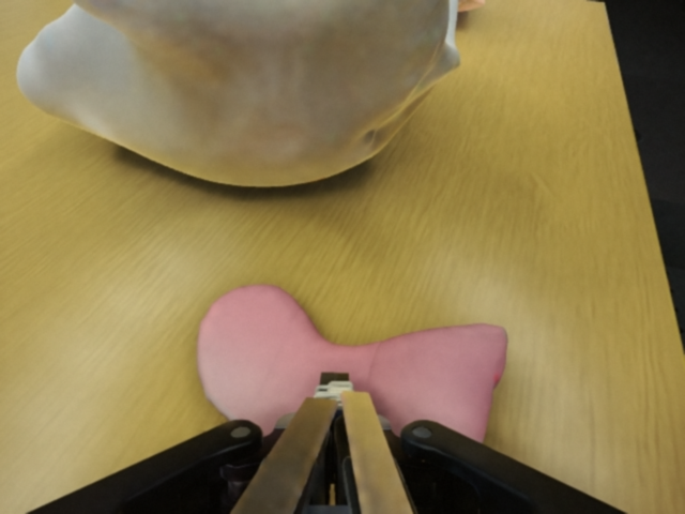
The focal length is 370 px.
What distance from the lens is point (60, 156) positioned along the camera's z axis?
1.010 ft

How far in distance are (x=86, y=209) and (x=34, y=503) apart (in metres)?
0.19

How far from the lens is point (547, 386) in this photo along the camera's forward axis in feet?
0.62

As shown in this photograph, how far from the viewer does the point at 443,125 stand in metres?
0.35

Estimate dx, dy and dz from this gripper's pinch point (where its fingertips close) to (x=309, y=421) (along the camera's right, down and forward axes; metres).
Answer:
(-0.005, -0.017, -0.061)

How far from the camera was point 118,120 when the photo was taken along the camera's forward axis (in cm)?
21.9

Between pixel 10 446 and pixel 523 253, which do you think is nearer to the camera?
pixel 10 446

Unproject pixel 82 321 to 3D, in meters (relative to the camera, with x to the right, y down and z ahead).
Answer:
(-0.147, 0.037, 0.209)

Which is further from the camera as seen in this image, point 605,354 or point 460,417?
point 605,354

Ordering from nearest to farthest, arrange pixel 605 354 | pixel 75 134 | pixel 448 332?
pixel 448 332
pixel 605 354
pixel 75 134

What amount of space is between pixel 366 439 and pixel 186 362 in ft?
0.47

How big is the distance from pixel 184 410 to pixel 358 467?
13.8 cm

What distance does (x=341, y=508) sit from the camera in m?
0.08

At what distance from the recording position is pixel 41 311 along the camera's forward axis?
21.3 cm

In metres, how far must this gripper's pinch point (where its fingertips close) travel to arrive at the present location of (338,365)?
0.02

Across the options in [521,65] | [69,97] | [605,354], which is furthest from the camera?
[521,65]

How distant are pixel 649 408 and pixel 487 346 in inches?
3.91

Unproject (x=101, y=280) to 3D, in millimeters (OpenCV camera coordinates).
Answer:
(-149, 14, 228)

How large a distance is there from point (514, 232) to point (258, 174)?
0.18m

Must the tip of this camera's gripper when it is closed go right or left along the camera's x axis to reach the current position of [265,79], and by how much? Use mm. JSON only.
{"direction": "left", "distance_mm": 32}

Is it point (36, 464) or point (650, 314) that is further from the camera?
point (650, 314)

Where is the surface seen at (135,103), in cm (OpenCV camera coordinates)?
(-11.2, -8.3, 20.0)

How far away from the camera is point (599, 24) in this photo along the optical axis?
1.731ft

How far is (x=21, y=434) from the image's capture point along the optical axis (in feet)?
0.56

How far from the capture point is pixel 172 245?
24.7 cm

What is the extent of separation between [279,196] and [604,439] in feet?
0.79

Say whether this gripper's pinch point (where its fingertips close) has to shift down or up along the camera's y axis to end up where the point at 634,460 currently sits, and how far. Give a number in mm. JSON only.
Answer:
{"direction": "down", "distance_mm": 36}
